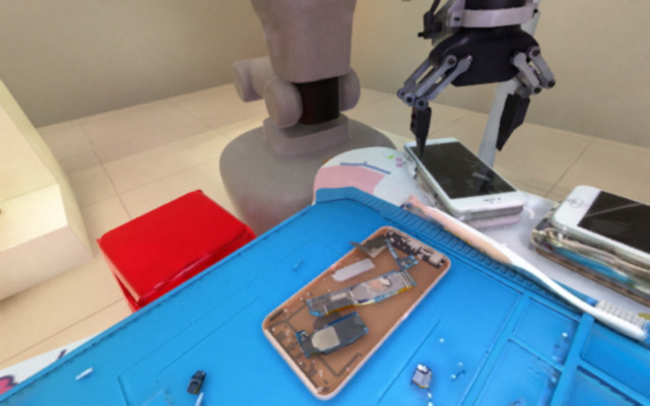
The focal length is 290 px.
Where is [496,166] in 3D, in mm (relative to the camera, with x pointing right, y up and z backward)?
(737, 155, -1239)

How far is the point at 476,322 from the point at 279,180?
61.3 cm

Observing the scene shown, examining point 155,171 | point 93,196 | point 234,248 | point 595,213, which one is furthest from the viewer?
point 155,171

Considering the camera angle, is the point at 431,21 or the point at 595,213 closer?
the point at 595,213

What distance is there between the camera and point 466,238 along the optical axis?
0.26m

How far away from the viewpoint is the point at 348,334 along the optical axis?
0.20 m

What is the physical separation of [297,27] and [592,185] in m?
1.22

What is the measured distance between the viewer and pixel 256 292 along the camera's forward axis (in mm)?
249

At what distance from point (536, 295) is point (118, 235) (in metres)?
0.69

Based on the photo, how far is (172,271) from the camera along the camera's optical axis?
50.2 centimetres

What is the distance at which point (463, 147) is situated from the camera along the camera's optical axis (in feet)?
1.23

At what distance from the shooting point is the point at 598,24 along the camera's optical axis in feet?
4.10

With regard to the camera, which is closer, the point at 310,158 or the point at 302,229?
the point at 302,229

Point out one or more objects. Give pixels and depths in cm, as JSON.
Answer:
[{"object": "phone screen", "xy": [631, 220], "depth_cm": 22.4}, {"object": "brown phone housing", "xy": [279, 329], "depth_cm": 21.7}, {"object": "phone logic board", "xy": [366, 291], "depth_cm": 23.2}]

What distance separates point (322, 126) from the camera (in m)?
0.83

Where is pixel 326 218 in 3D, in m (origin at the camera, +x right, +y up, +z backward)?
(0.002, -0.018, -0.323)

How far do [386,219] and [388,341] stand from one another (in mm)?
137

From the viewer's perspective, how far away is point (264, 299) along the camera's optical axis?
0.795ft
